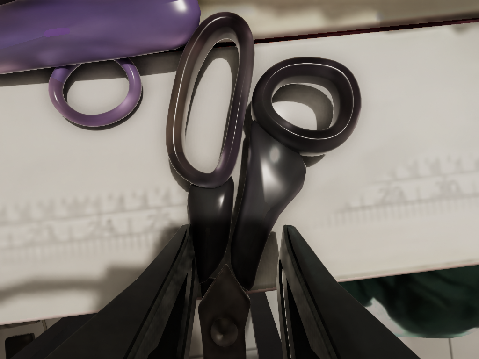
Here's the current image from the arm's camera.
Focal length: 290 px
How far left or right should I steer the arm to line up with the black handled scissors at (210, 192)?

Left 0.4in

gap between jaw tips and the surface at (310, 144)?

1.8in

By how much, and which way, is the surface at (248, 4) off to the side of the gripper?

Right 0.2in

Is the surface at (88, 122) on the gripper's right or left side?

Left

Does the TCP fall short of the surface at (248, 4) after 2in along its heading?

Yes

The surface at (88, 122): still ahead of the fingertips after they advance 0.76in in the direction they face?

Yes

